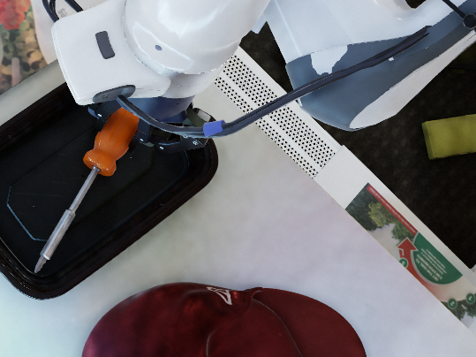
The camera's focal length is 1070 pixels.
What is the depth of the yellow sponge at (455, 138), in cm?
196.6
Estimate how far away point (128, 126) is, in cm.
96.2
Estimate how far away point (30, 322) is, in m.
0.95
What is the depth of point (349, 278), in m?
1.05
